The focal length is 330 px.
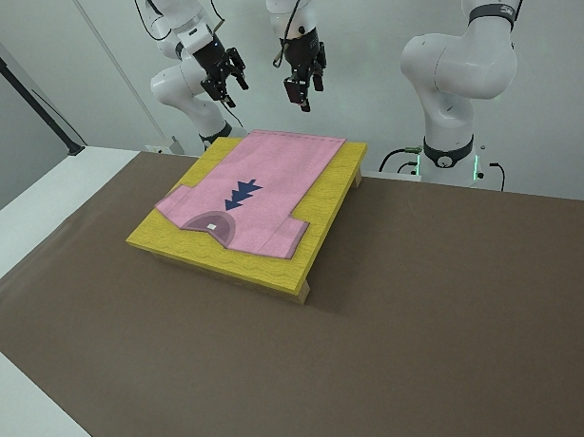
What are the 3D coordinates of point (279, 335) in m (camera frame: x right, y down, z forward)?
(-0.026, 0.236, 0.657)

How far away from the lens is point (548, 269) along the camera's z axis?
23.78 inches

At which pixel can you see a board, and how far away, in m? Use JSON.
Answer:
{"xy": [184, 246], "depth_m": 0.755}

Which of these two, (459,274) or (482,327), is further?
(459,274)

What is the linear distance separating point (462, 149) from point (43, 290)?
4.010 ft

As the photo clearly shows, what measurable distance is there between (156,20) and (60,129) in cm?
77.8

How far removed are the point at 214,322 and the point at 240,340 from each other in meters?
0.082

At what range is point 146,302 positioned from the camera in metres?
0.811

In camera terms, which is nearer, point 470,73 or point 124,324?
point 470,73

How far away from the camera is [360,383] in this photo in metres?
0.559

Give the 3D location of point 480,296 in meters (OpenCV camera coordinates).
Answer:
(0.345, 0.144, 0.603)

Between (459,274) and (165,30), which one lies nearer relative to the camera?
(459,274)

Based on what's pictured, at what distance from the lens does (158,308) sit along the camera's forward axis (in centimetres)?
78.9

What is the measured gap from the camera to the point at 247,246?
0.694 m

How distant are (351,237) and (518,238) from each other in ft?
1.091

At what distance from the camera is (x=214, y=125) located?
1.210 m

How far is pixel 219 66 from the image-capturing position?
0.825 m

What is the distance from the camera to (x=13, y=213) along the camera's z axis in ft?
4.371
